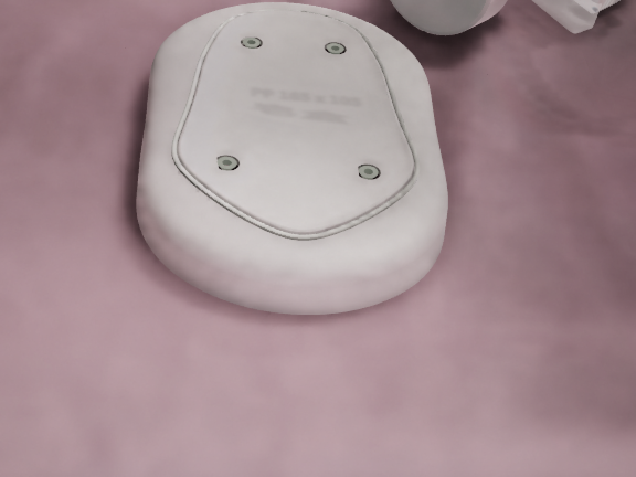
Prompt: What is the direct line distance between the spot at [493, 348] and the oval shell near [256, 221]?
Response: 86 mm

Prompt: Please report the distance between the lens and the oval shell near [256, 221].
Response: 445 mm

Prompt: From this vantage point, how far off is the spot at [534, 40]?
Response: 590 mm

